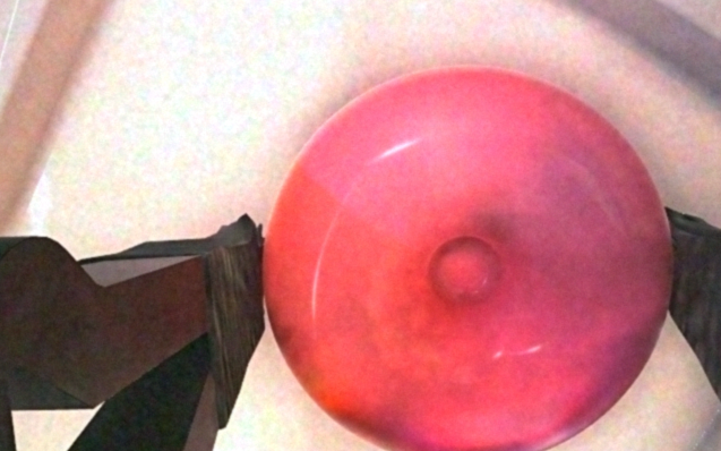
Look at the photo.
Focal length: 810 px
the surface at (x=662, y=311) z-depth (cm) = 11.1
lens-to-surface at (x=713, y=399) distance (cm) = 14.7
Euclidean the surface at (x=96, y=44)–the surface at (x=113, y=95) (cm) = 0.9
depth order the surface at (x=421, y=393) vs the surface at (x=113, y=95) - farther = surface at (x=113, y=95)
3D dist the surface at (x=713, y=399) to the surface at (x=51, y=195) (cm) = 12.3
